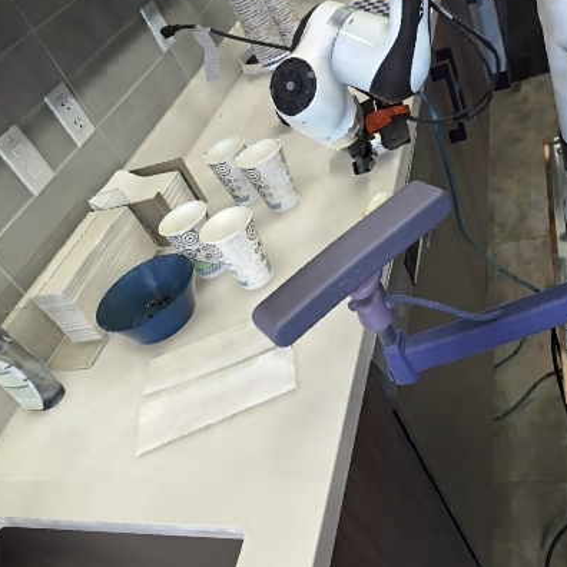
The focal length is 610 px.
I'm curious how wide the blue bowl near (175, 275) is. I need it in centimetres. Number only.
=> 16.6
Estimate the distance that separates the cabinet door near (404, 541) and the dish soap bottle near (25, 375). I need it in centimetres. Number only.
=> 60.2
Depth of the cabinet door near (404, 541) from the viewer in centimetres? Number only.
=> 85.7
